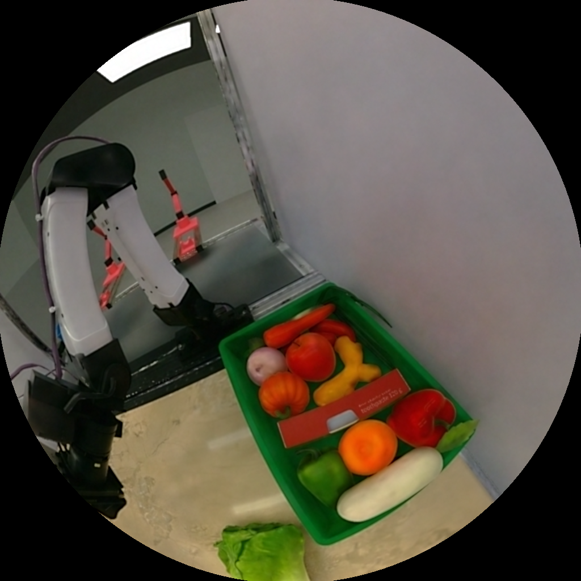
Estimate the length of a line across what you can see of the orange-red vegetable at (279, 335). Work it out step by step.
True span: about 17.2 cm
Edge pixels: (249, 350), (335, 308)
Span in the image = sqrt((335 - 249)^2 + (350 - 308)^2) = 96 px
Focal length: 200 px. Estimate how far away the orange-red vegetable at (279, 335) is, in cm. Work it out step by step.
Depth = focal length * true span / span in the image = 200 * 17.2 / 96 = 35.8 cm
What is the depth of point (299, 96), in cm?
20.1
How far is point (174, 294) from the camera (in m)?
0.281
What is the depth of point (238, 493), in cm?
19.5
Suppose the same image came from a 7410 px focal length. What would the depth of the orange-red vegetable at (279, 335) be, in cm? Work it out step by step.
Depth = focal length * true span / span in the image = 7410 * 17.2 / 96 = 1327.6 cm
